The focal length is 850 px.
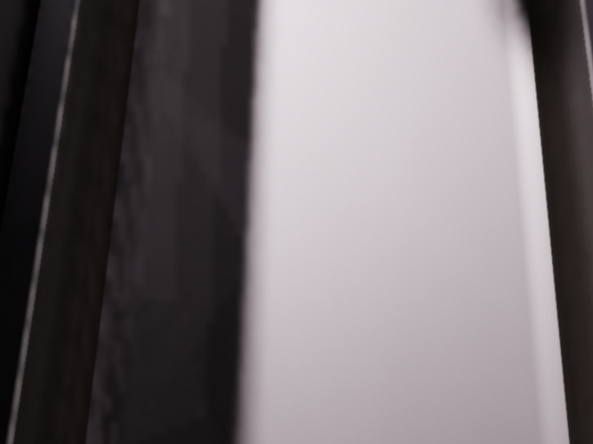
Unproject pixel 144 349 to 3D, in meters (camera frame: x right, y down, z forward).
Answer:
(-0.016, 0.013, 0.092)

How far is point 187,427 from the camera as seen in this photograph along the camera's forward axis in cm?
8.9

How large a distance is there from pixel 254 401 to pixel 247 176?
0.083 ft

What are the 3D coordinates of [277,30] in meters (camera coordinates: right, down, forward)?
(-0.002, -0.024, 0.105)

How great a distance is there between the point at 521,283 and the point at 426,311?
1.1 centimetres

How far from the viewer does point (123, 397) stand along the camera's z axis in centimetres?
9.0

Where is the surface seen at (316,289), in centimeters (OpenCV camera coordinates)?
(0.2, 0.7, 9.3)

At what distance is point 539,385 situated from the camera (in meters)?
0.086

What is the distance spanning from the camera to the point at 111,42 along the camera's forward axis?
0.101 m

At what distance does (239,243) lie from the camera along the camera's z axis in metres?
0.095

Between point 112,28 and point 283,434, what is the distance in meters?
0.051

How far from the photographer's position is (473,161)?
95 mm

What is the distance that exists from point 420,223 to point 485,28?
2.7 cm

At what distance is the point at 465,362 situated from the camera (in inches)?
3.46

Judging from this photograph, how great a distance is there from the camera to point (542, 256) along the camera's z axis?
9.1cm

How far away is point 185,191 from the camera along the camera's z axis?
3.85 inches

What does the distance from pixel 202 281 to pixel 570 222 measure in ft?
0.133
